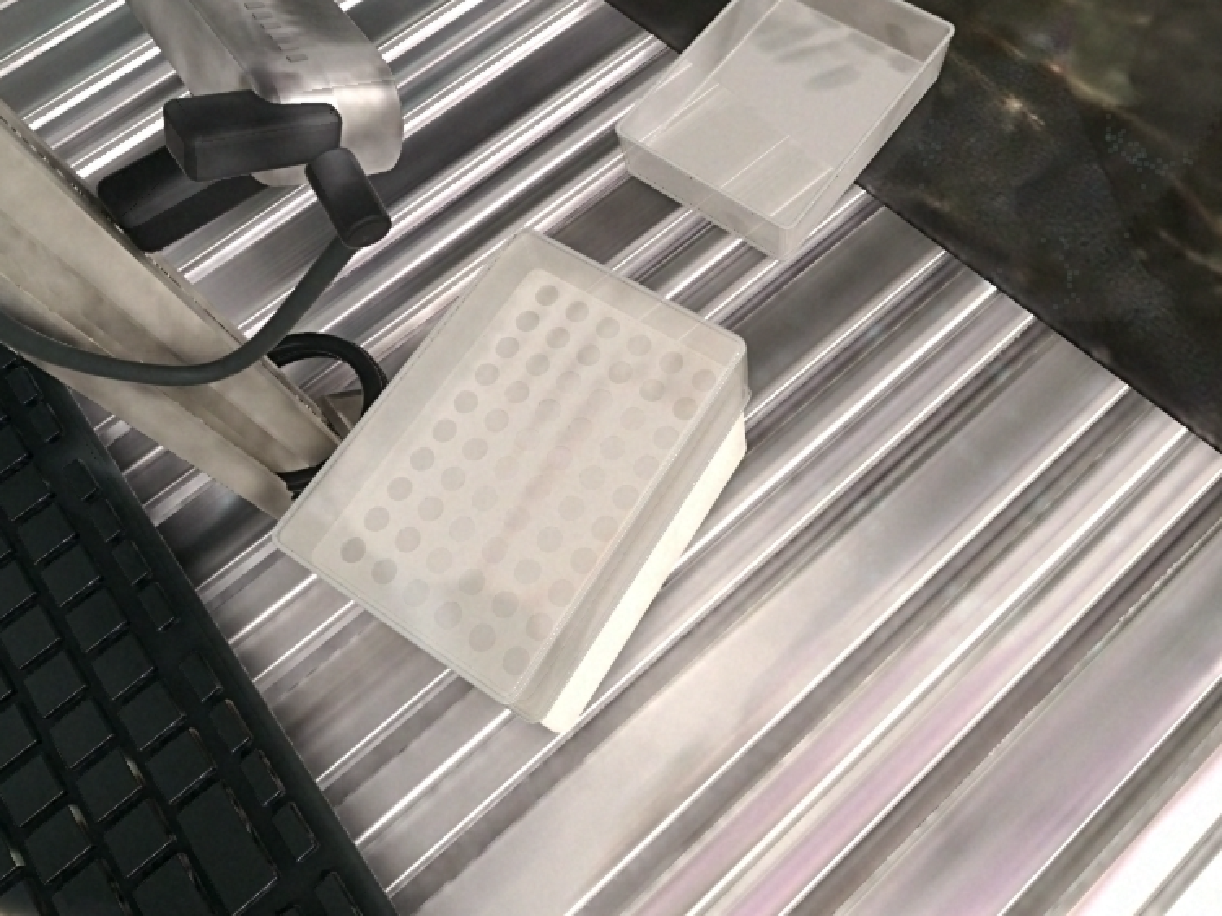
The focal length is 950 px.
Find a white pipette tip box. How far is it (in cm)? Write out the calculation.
Location: (493, 558)
Edge pixels: (412, 642), (657, 293)
Size in pixels = √((657 − 412)² + (642 − 293)²) = 426 px
Physical size ≈ 11.2 cm
Depth = focal length × physical size / size in pixels = 950 × 11.2 / 426 = 25.0 cm
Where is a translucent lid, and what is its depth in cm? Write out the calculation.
Location: (855, 62)
Edge pixels: (704, 28), (868, 161)
Size in pixels = √((868 − 704)² + (161 − 28)²) = 211 px
Physical size ≈ 8.6 cm
Depth = focal length × physical size / size in pixels = 950 × 8.6 / 211 = 38.7 cm
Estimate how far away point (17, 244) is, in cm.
18.1
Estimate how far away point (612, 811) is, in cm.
28.7
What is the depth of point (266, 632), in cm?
31.7
